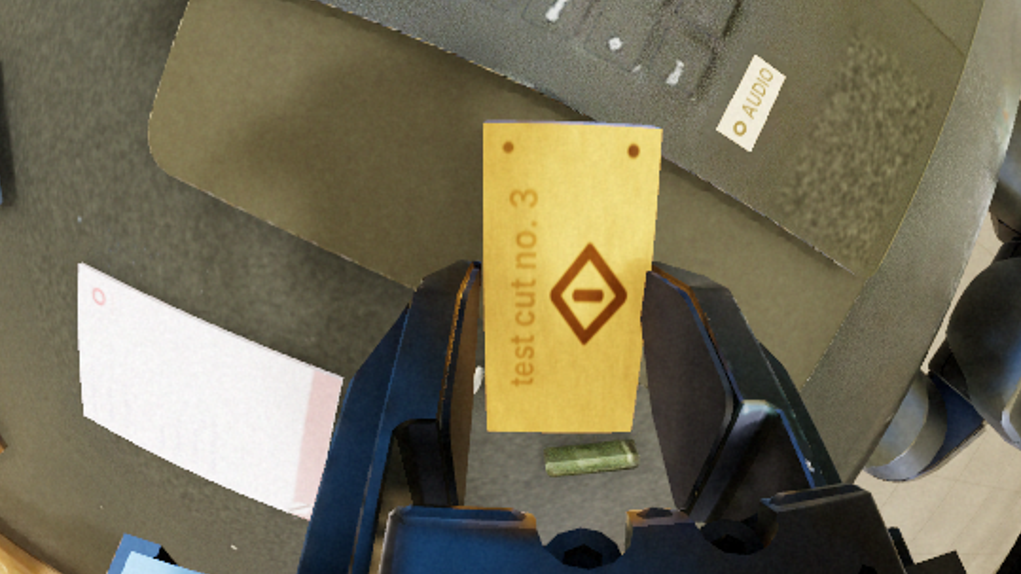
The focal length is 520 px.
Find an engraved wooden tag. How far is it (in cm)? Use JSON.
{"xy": [563, 184], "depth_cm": 9.5}
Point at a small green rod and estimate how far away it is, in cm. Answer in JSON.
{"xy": [567, 459], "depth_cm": 19.5}
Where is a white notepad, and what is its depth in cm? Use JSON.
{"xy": [262, 393], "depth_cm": 19.0}
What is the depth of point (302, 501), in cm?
20.8
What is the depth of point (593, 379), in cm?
11.0
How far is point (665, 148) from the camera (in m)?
0.135
